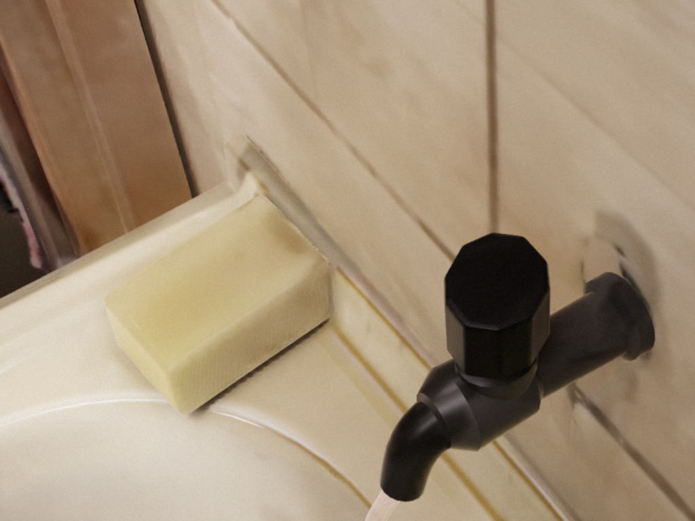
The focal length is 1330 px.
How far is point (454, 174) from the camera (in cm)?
48.4
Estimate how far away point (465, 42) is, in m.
0.426
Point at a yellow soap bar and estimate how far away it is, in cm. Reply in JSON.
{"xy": [197, 293], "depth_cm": 63.9}
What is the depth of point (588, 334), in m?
0.399
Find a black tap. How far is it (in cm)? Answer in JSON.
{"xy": [590, 319], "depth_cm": 40.1}
